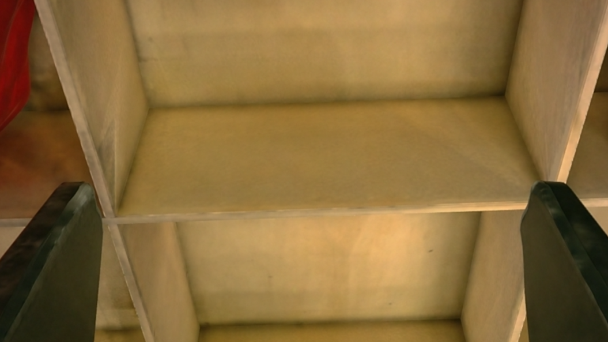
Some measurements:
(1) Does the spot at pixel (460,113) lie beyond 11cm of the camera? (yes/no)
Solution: yes
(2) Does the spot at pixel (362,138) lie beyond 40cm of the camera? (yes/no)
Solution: no
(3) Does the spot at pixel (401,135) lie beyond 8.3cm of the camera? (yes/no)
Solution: yes
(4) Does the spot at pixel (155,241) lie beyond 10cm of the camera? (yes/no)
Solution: yes
